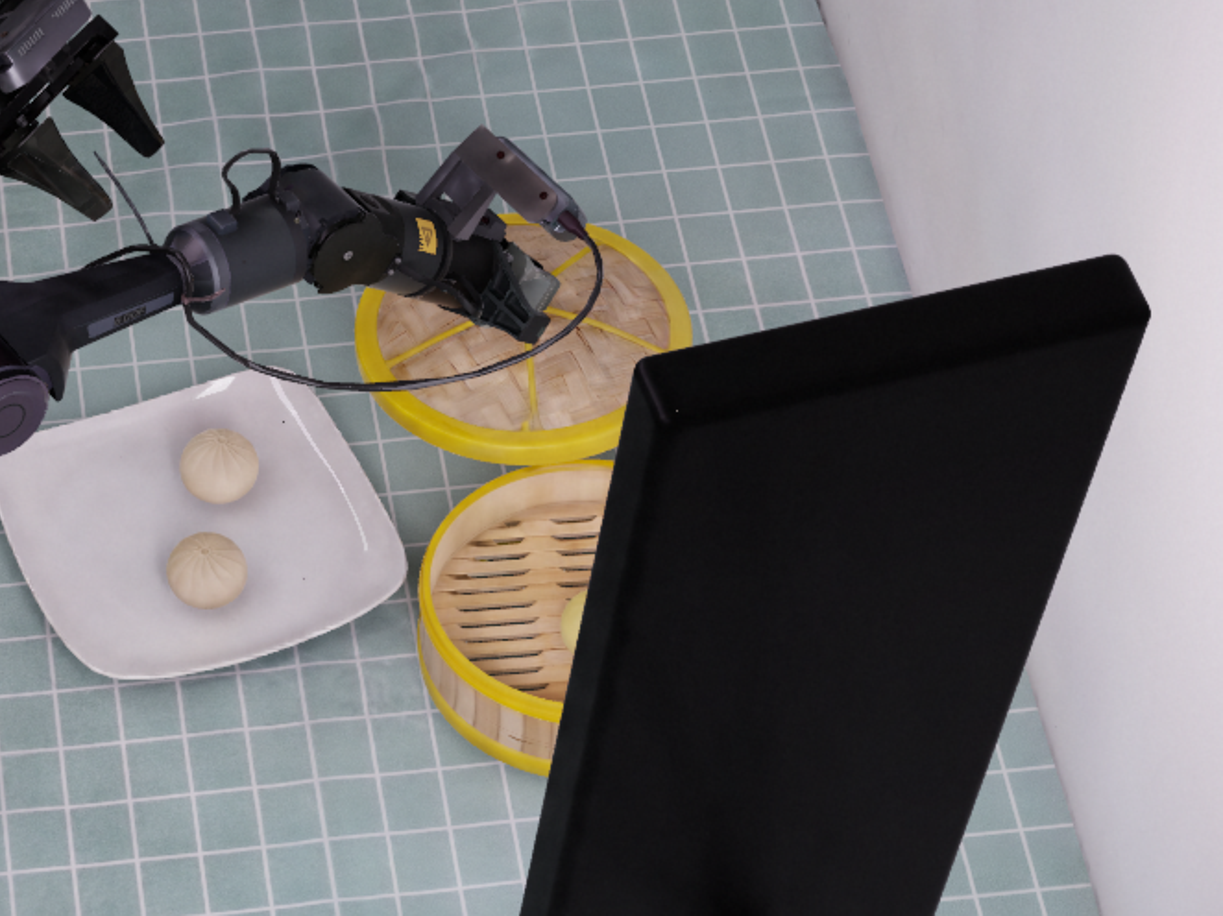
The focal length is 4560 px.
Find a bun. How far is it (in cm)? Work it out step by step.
Position in the image: (213, 569)
Edges: (166, 570), (247, 570)
Apparent size = 247 - 166 = 81 px
Real size: about 5.2 cm
Distance = focal length * real size / apparent size = 4560 * 5.2 / 81 = 292.7 cm
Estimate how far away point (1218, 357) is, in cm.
242.6
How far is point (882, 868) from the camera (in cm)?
189.8
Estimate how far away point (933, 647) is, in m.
1.752
